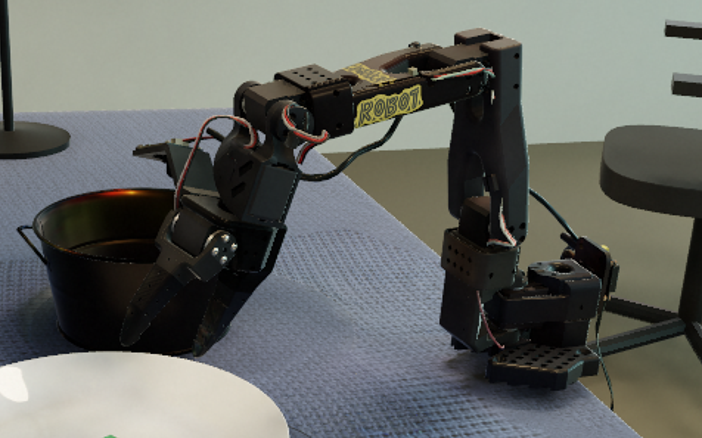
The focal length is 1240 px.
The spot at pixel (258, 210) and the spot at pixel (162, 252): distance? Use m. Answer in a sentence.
distance from the spot at pixel (258, 210) to the spot at pixel (162, 252) is roughly 0.07 metres
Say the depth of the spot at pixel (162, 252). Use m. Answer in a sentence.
The estimated depth of the spot at pixel (162, 252) from the camera is 0.76 metres.
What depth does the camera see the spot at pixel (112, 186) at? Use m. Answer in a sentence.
The range from the camera to the spot at pixel (112, 186) is 1.32 metres.
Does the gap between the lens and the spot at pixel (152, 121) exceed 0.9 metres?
Yes
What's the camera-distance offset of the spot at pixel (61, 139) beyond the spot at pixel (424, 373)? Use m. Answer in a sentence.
The camera's distance to the spot at pixel (61, 139) is greater than its distance to the spot at pixel (424, 373) by 0.51 metres.
